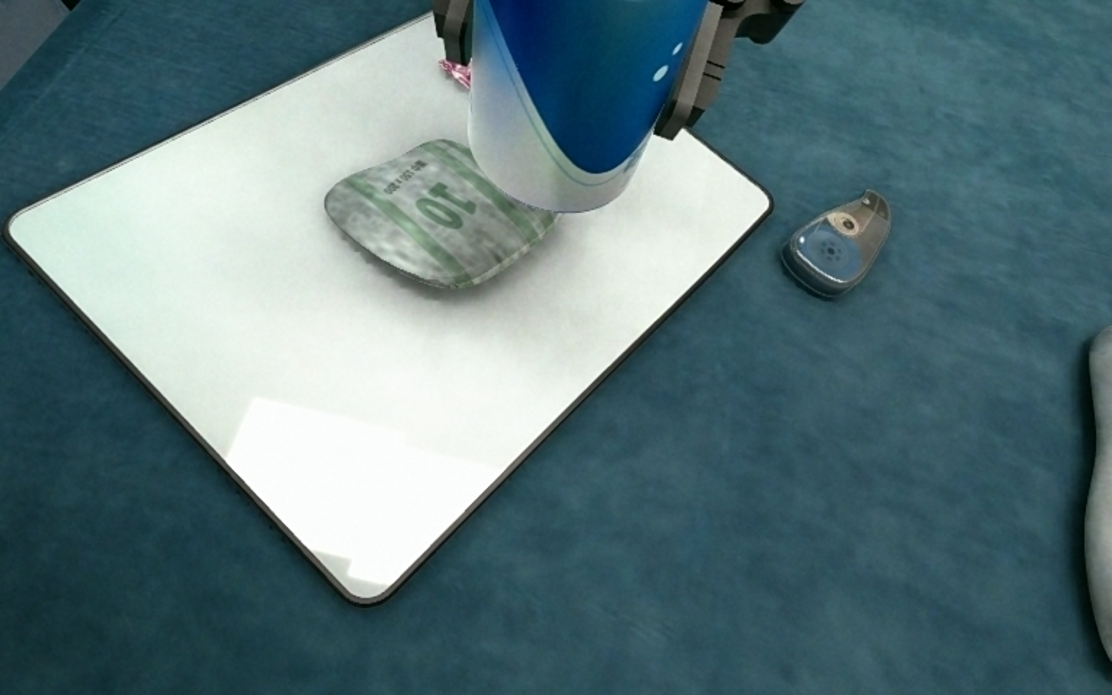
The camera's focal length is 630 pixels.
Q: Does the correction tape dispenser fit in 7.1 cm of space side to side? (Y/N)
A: Y
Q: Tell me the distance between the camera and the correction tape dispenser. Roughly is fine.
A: It's roughly 34 cm from the lens.
